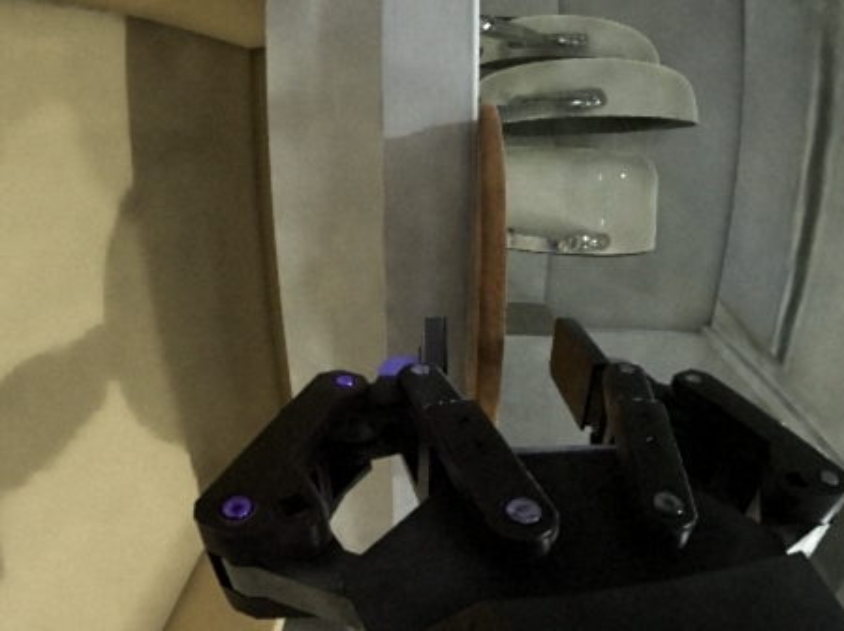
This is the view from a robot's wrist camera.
Operator: tool tip to the cream pot @ (x=551, y=183), distance please
A) 16 inches
B) 55 inches
C) 30 inches
D) 100 inches
Robot: A
Operator: I need to know which of the round trivet @ (x=495, y=192) and the spot at pixel (x=162, y=427) is closer to the gripper fingertips.
A) the spot at pixel (x=162, y=427)
B) the round trivet @ (x=495, y=192)
Robot: B
Operator: Tell me which way, left or right, the TCP should go for the spot at pixel (x=230, y=457).
A) right
B) left
Robot: B
Operator: Could you estimate how far the spot at pixel (x=230, y=457) is from the camera?
A) 8 inches
B) 4 inches
C) 15 inches
Robot: C
